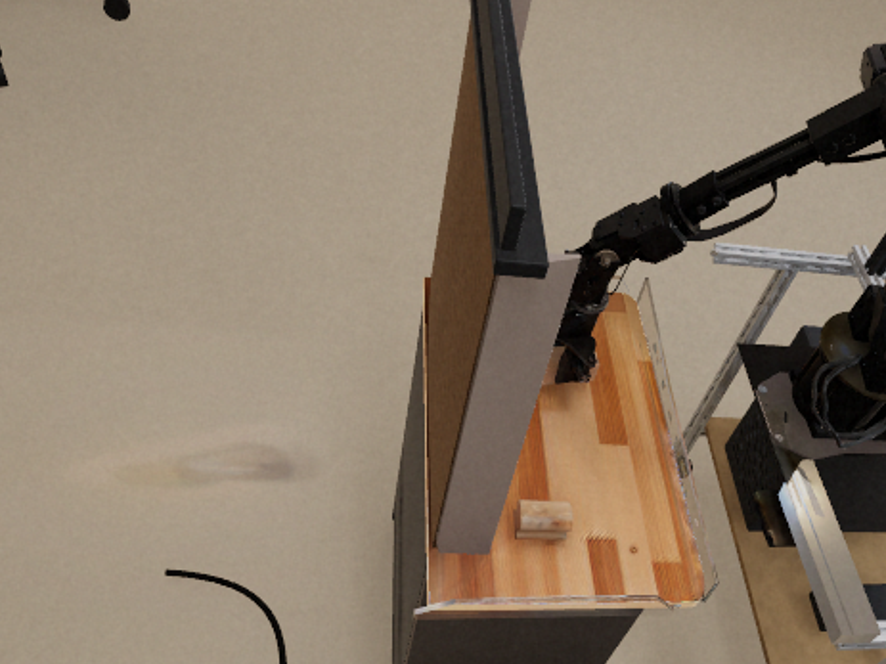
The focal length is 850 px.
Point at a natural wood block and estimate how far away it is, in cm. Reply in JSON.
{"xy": [548, 525], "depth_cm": 76.4}
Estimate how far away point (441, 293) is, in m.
0.79
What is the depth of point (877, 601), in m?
1.22
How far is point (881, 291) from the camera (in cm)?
78.6
